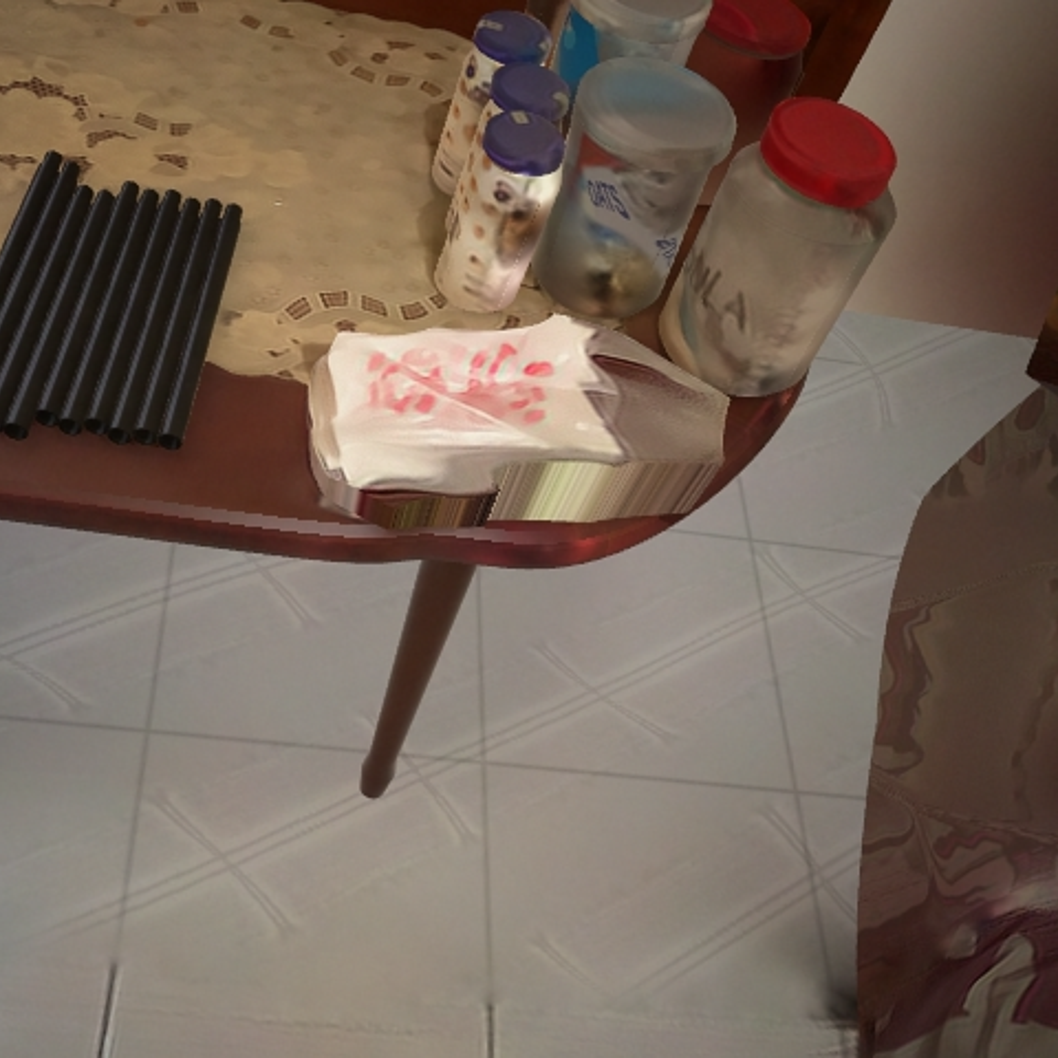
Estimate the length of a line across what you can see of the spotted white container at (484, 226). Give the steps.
Real size ≈ 6.4 cm
Endpoints: (454, 216), (535, 244)
Size in pixels = √((535 − 454)² + (244 − 216)²) = 86 px
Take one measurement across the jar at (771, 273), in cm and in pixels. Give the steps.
Real size ≈ 11.9 cm
Endpoints: (696, 239), (844, 307)
Size in pixels = √((844 − 696)² + (307 − 239)²) = 163 px
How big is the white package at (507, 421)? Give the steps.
Real size ≈ 29.3 cm
Endpoints: (308, 432), (727, 410)
Size in pixels = √((727 − 308)² + (432 − 410)²) = 420 px
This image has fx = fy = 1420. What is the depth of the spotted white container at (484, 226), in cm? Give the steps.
Distance from the camera = focal length × real size / size in pixels = 1420 × 6.4 / 86 = 105.7 cm
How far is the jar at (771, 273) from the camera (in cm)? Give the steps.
Distance from the camera = focal length × real size / size in pixels = 1420 × 11.9 / 163 = 103.7 cm
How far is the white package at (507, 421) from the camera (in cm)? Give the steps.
Distance from the camera = focal length × real size / size in pixels = 1420 × 29.3 / 420 = 99.1 cm
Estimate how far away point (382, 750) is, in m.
1.543
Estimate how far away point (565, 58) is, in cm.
110.4
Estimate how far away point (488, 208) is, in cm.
102.8
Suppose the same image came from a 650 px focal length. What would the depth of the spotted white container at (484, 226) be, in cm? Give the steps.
Distance from the camera = focal length × real size / size in pixels = 650 × 6.4 / 86 = 48.4 cm
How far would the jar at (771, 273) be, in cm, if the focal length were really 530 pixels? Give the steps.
Distance from the camera = focal length × real size / size in pixels = 530 × 11.9 / 163 = 38.7 cm
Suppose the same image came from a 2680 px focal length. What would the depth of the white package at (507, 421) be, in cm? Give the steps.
Distance from the camera = focal length × real size / size in pixels = 2680 × 29.3 / 420 = 187.0 cm
